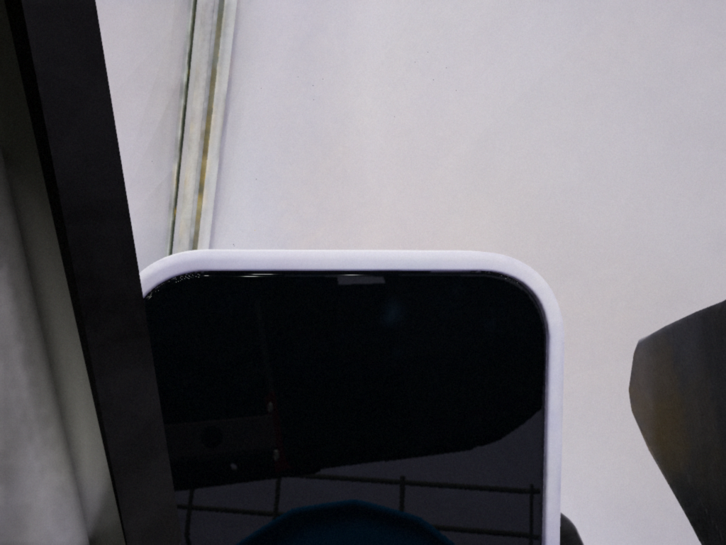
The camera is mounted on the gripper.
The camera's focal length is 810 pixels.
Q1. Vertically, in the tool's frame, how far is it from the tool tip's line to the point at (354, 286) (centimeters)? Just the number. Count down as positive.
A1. -0.2

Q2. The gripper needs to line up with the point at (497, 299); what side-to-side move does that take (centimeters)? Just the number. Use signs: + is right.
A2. 2.3

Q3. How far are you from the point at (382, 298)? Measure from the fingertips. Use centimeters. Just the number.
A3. 0.9

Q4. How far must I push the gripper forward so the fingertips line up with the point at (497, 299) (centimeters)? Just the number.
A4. 1.2

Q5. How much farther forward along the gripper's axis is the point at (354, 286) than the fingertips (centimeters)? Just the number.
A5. 0.9

